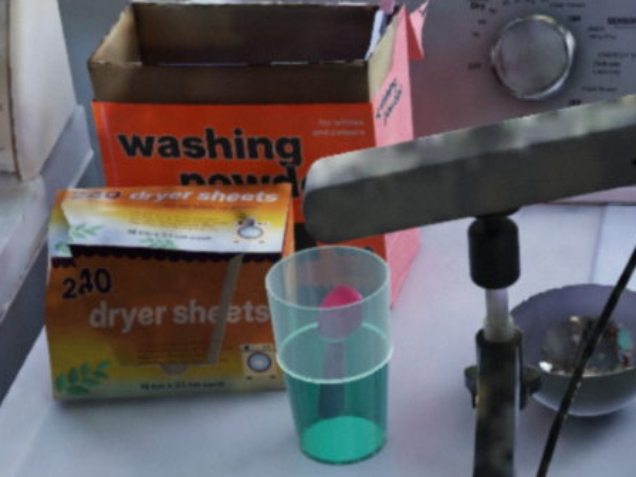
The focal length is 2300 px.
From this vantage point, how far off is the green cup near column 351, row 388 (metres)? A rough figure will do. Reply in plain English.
1.6 m from the camera.
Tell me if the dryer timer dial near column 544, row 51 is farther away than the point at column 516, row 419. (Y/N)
Y
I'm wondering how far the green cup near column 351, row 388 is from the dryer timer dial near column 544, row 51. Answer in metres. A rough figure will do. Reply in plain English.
~0.4 m
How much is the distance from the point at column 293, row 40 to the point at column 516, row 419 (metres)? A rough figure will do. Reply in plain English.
Close to 0.8 m.
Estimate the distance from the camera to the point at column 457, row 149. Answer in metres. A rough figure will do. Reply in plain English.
It's about 1.1 m away.
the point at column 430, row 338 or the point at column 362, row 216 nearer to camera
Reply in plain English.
The point at column 362, row 216 is in front.
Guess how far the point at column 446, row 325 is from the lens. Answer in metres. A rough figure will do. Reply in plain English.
It's about 1.8 m away.
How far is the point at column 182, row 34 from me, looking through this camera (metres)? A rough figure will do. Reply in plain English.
Maybe 1.8 m.
